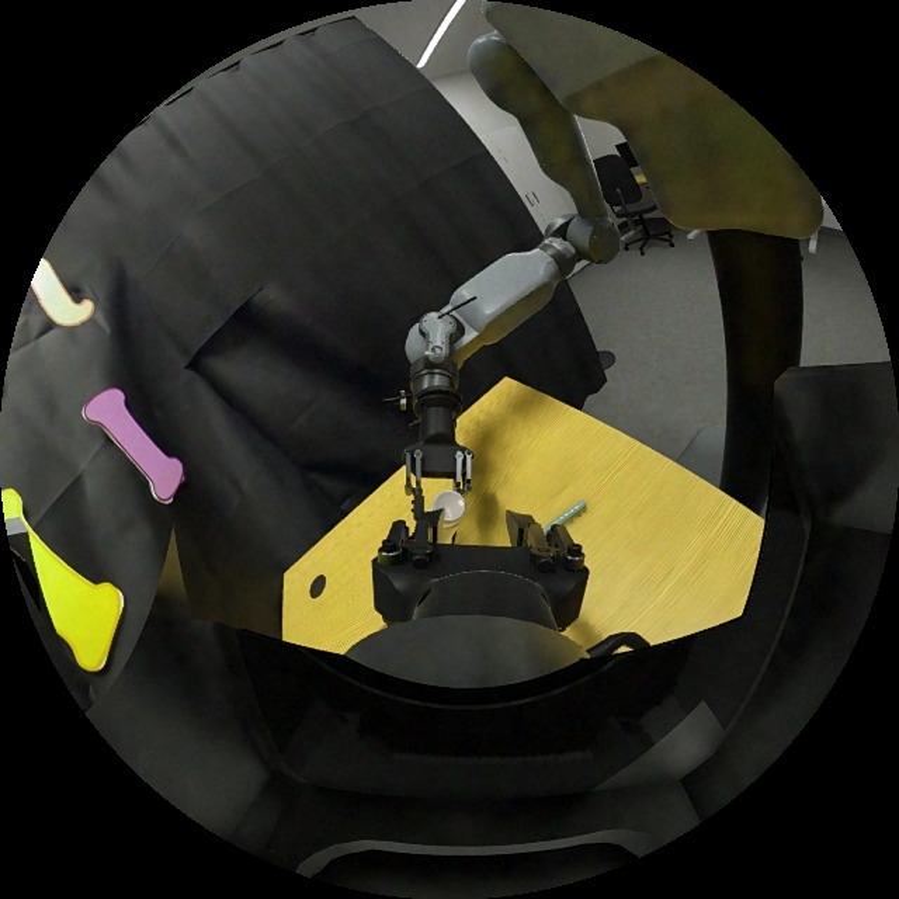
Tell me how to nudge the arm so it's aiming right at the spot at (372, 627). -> left by 6.3 inches, then down by 10.7 inches
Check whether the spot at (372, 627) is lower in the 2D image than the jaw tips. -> yes
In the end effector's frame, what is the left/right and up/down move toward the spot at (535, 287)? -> right by 3.9 inches, then up by 11.0 inches
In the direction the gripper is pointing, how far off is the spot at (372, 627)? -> approx. 7.2 inches
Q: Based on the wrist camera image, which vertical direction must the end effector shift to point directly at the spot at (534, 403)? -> up
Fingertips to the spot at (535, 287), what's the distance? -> approx. 14.5 inches
